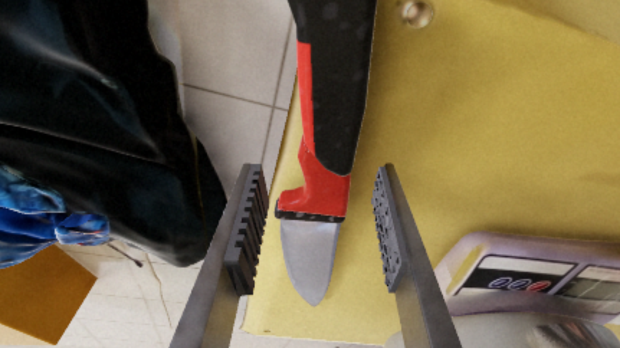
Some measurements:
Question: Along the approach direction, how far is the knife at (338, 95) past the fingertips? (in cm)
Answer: The knife at (338, 95): 1.2 centimeters.

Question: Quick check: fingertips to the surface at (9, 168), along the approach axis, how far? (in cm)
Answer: Around 16.1 centimeters to go.

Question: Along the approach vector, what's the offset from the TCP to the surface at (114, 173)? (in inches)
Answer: Around 7.3 inches to go.

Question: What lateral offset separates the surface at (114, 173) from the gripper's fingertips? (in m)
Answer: Should be 0.287 meters to the left.

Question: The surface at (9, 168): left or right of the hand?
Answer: Left for the surface at (9, 168).

